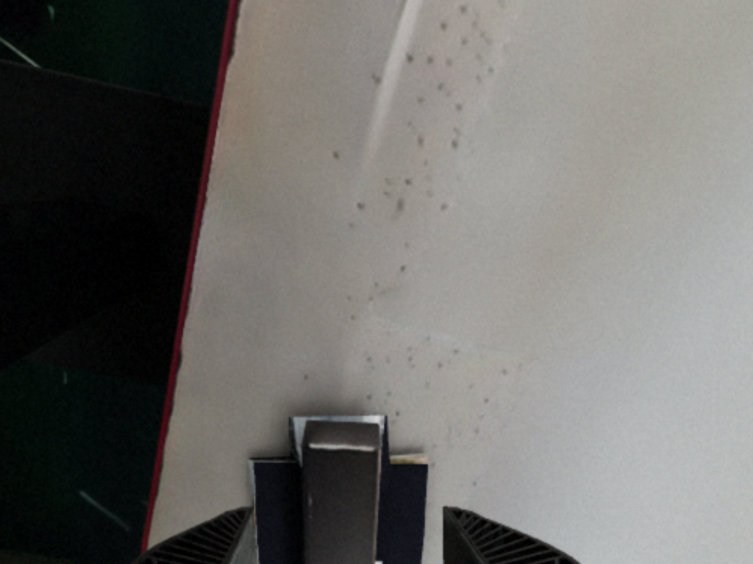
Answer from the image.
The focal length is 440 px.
the spot at (425, 210) lateral offset from jaws = 4.4 centimetres to the right
the spot at (425, 210) approach depth from the fingertips = 6.1 centimetres
tool tip to the spot at (354, 540) along axis = 9.5 centimetres
TCP correction for the spot at (354, 540) = 0.8 centimetres to the right, then 4.1 centimetres down
